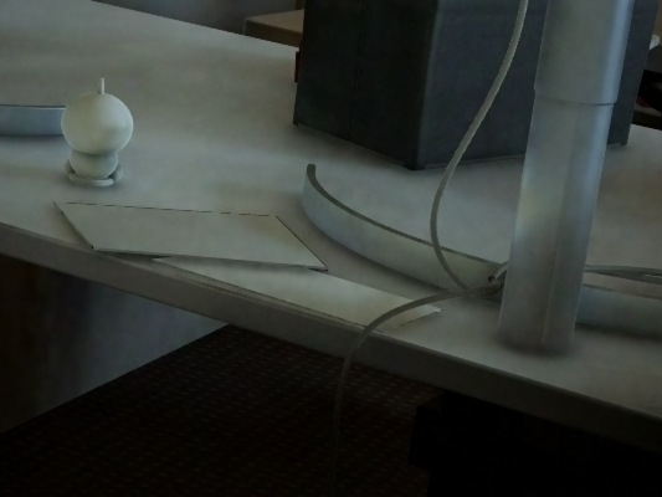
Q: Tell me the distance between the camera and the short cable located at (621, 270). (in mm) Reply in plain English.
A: Seen from the camera, the short cable located at (621, 270) lies at a depth of 1122 millimeters.
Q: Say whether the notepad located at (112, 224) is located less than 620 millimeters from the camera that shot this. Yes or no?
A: No.
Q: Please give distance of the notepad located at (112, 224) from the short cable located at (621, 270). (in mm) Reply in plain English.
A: The distance separating the notepad located at (112, 224) and the short cable located at (621, 270) is roughly 315 millimeters.
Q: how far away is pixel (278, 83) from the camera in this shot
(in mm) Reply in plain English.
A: In this image, the depth of pixel (278, 83) is roughly 1620 millimeters.
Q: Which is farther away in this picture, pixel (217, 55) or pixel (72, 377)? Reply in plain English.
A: In terms of distance to the camera, between pixel (217, 55) and pixel (72, 377) the larger belongs to pixel (72, 377).
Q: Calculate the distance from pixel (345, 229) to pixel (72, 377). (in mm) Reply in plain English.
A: The direct distance between pixel (345, 229) and pixel (72, 377) works out to 1827 millimeters.
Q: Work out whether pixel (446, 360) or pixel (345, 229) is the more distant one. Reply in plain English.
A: Measured from the camera, the farther of pixel (446, 360) and pixel (345, 229) is pixel (345, 229).
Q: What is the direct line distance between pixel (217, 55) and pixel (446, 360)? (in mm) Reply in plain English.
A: As the crow flies, pixel (217, 55) to pixel (446, 360) is 786 millimeters.
